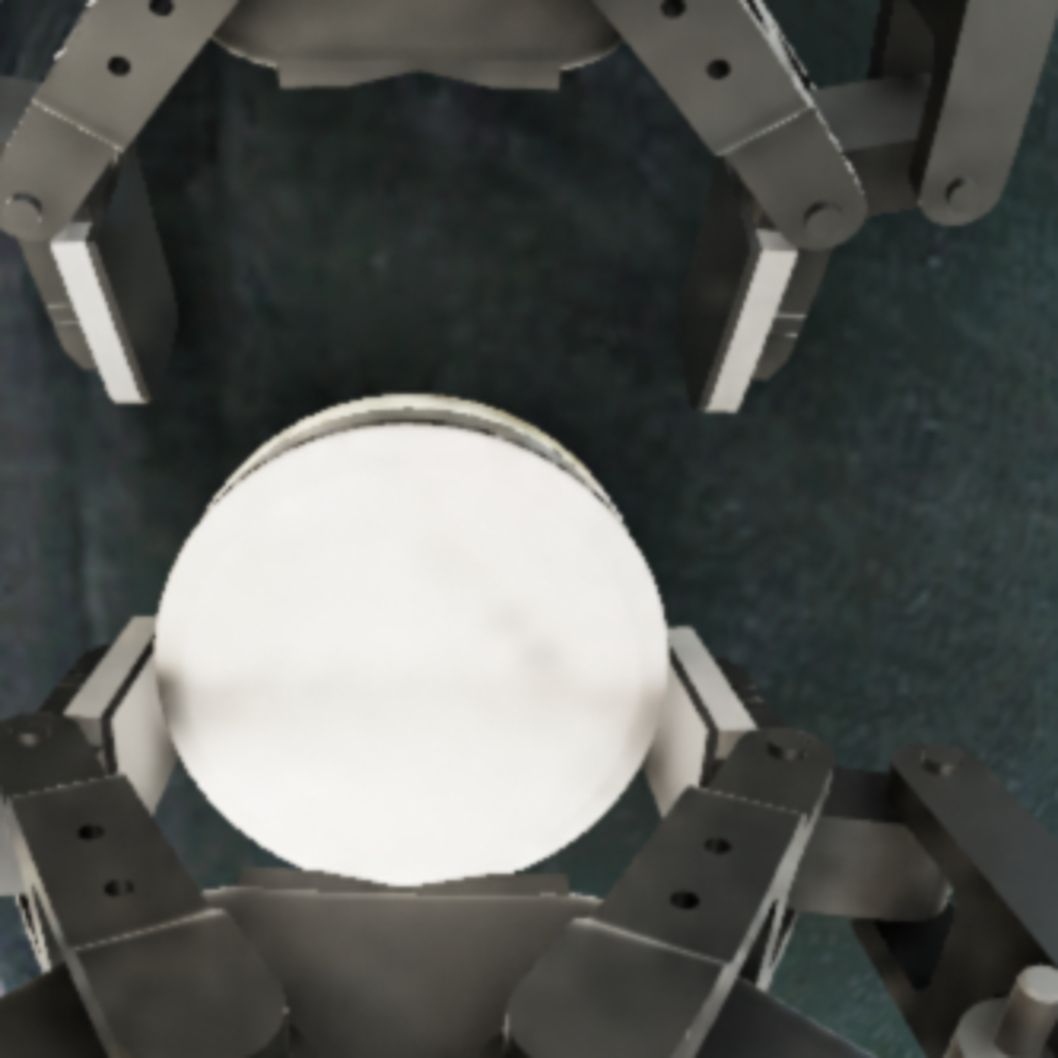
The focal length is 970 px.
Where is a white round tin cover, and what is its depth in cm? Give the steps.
Pixel: (484, 649)
Edges: (156, 656), (666, 656)
Size in pixels = 666 - 156 = 510 px
True size: about 7.1 cm
Distance = focal length * true size / size in pixels = 970 * 7.1 / 510 = 13.5 cm
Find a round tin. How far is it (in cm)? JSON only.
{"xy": [433, 408], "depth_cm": 13.5}
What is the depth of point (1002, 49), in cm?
8.9
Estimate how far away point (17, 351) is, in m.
0.171
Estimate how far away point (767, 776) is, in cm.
10.0
